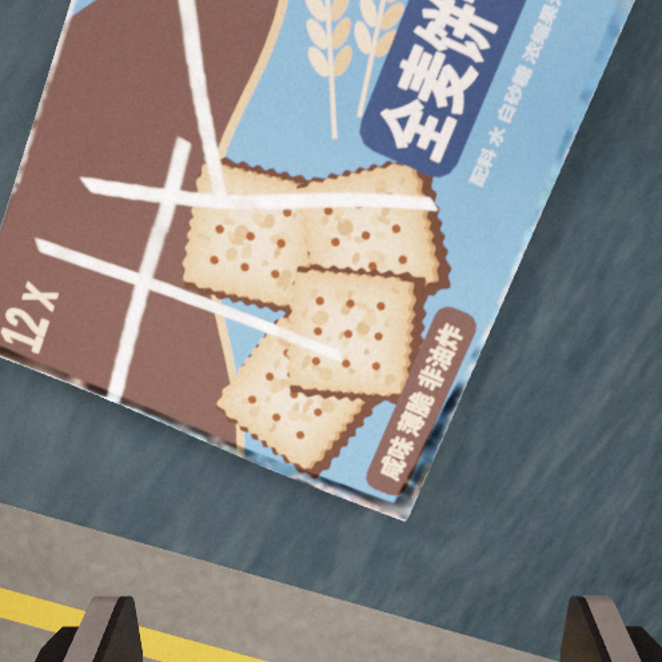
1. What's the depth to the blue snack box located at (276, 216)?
7.8 in
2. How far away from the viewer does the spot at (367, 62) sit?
7.5 in
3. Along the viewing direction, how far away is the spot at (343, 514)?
10.6 in
